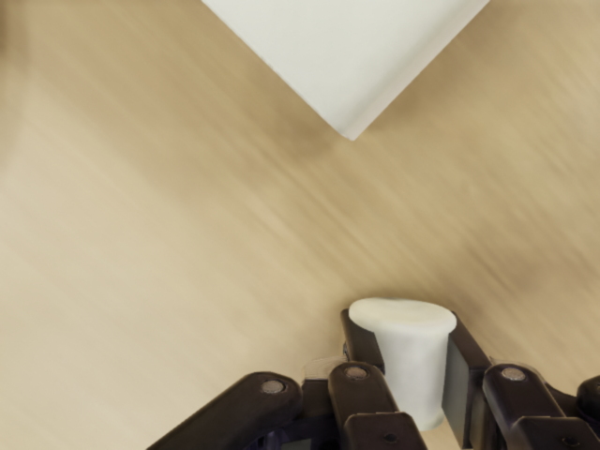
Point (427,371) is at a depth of fifteen centimetres.
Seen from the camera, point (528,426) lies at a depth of ten centimetres.
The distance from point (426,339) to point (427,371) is one centimetre.
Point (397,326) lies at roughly fifteen centimetres from the camera.
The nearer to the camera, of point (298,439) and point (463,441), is point (298,439).
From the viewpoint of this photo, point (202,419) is ten centimetres away.
